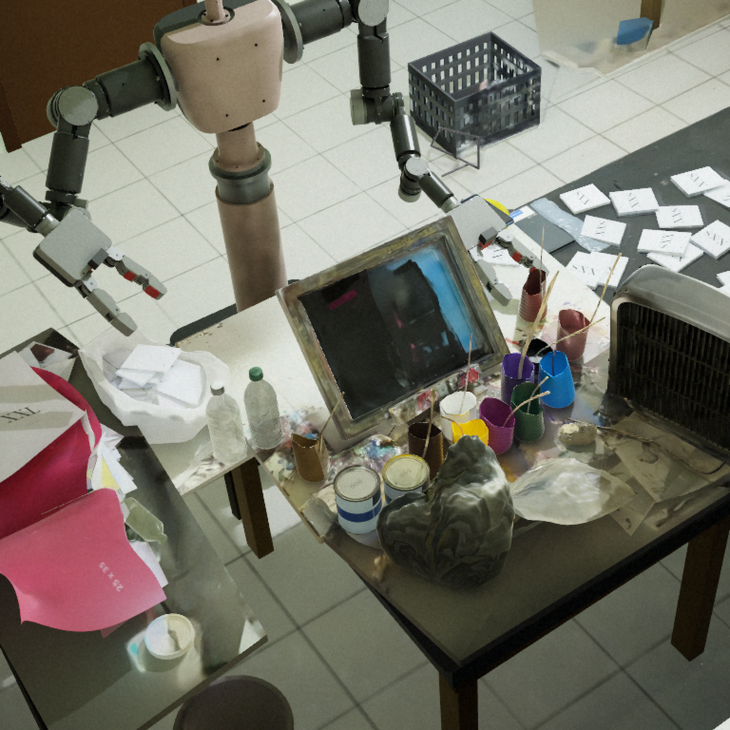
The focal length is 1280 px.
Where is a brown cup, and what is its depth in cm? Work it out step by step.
Location: (307, 469)
Endpoints: (307, 438), (316, 481)
Apparent size = sqrt((316 - 307)^2 + (481 - 438)^2) = 44 px
Real size ≈ 9.7 cm
Depth = focal length * real size / apparent size = 1280 * 9.7 / 44 = 282.2 cm
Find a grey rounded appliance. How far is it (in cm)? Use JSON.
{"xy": [663, 316], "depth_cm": 261.3}
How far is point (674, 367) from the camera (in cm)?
271.0
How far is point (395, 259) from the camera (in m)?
2.913
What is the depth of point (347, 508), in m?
2.616
